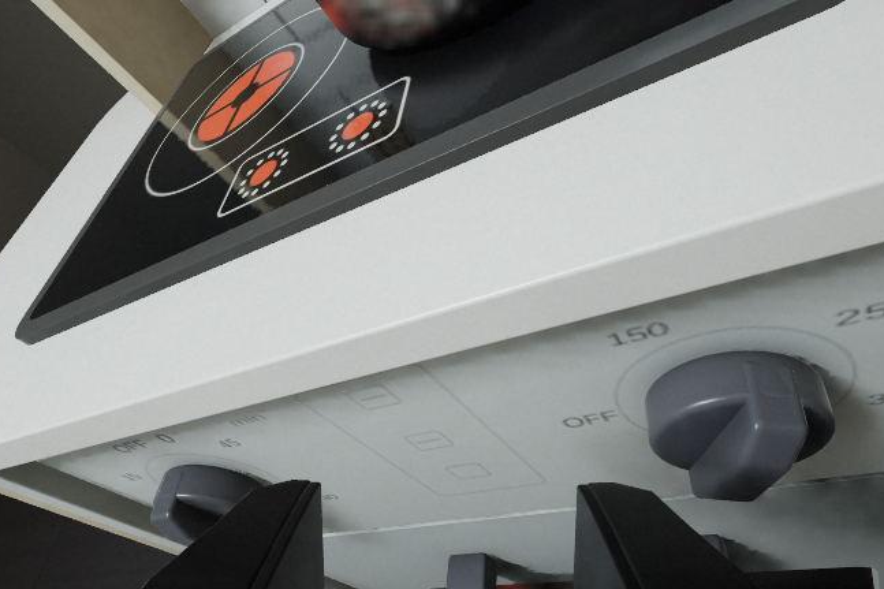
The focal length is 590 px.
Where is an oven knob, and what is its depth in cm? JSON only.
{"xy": [745, 436], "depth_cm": 11.9}
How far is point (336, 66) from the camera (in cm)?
20.0
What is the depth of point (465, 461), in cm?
18.6
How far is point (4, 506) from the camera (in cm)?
138.4
